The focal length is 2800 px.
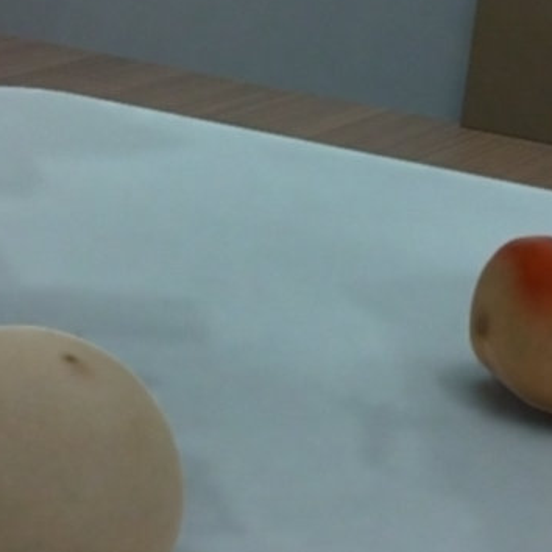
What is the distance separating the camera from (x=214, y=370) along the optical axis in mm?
719

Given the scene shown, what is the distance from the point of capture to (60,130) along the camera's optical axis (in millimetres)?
992

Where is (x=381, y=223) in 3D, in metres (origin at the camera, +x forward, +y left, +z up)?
(0.907, -0.034, 0.017)

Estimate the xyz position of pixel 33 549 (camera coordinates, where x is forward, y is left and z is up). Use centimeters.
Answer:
(51.1, 4.4, -5.0)

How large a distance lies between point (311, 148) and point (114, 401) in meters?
0.50

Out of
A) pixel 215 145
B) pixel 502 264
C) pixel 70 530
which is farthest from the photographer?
pixel 215 145

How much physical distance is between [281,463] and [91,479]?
142mm

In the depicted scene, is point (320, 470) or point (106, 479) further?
point (320, 470)

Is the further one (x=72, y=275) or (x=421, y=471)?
(x=72, y=275)

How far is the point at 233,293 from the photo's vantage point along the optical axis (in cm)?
79.7

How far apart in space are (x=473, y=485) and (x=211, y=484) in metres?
0.06

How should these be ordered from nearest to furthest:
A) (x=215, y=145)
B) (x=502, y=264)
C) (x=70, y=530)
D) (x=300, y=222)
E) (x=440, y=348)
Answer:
(x=70, y=530), (x=502, y=264), (x=440, y=348), (x=300, y=222), (x=215, y=145)

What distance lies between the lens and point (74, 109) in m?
1.03

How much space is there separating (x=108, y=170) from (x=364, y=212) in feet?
0.29

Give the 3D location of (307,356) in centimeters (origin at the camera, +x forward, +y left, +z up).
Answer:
(74.2, -0.8, -2.1)

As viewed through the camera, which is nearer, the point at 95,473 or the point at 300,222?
the point at 95,473

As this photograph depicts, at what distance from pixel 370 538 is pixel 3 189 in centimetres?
31.5

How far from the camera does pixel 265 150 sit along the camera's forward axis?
1.00 metres

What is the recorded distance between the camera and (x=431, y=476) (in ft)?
2.15

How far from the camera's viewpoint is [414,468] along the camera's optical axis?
2.159 feet

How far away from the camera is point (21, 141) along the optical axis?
3.168ft

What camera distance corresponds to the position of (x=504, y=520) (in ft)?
2.06

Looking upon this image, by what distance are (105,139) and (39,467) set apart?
482mm
